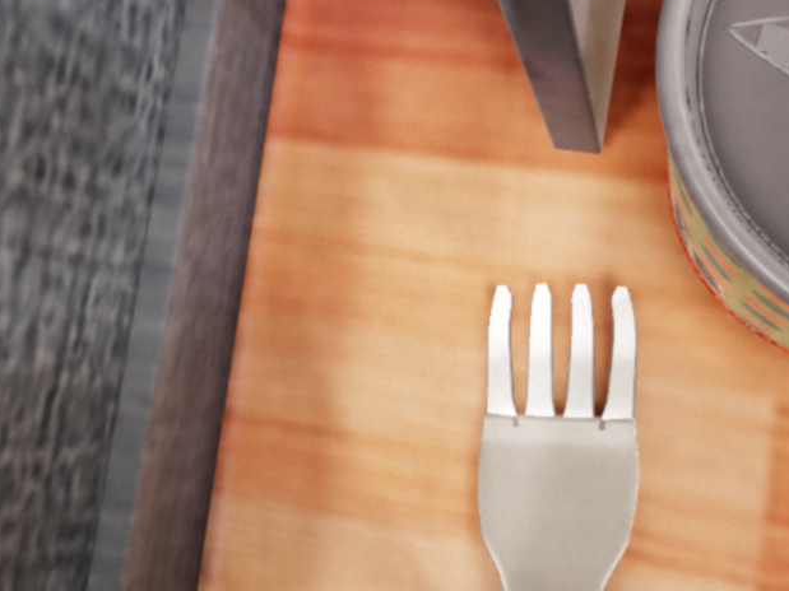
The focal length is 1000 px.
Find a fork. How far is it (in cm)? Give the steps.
Location: (532, 538)
Edge pixels: (480, 437), (637, 437)
Apparent span = 637 - 480 = 157 px
Physical span ~ 2.6 cm
Depth = focal length * physical span / apparent span = 1000 * 2.6 / 157 = 16.6 cm
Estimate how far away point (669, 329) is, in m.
0.168
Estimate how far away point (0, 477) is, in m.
0.133
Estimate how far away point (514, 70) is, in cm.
17.9
